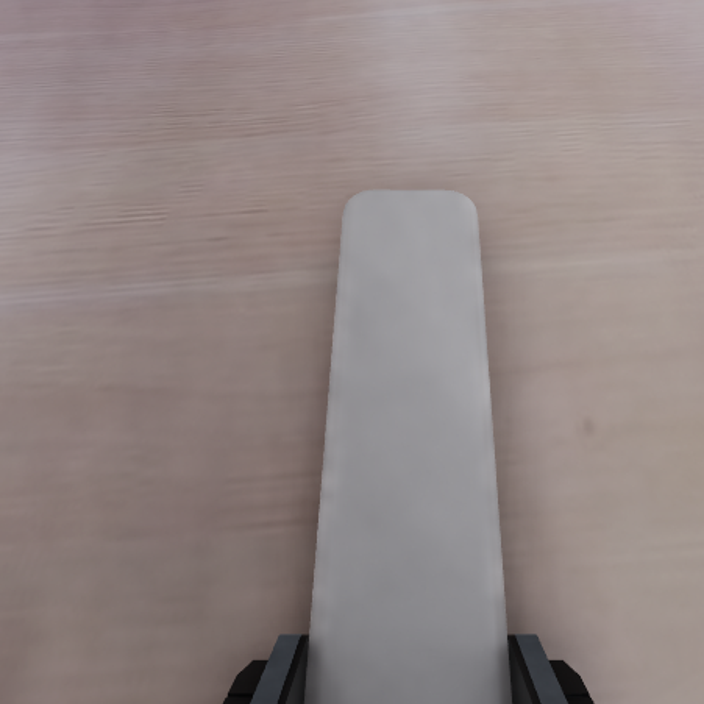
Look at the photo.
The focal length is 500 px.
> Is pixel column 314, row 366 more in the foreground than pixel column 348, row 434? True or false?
False
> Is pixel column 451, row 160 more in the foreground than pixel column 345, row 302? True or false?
False
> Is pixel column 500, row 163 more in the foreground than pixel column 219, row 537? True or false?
False
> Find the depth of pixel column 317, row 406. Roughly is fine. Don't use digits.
Seven inches
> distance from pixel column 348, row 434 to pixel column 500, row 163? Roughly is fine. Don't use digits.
Six inches
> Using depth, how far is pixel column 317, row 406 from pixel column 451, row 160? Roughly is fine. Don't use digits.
Five inches
